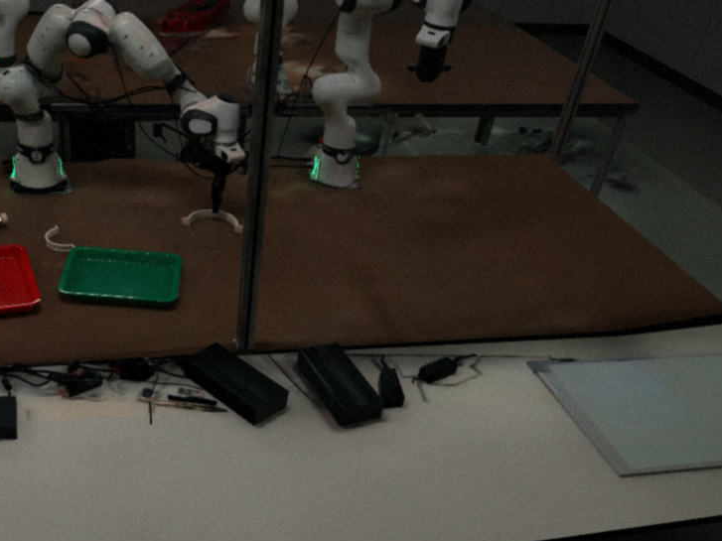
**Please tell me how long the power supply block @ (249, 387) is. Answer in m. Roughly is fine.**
roughly 0.3 meters

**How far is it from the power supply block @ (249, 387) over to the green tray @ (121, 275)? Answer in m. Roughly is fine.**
roughly 0.7 meters

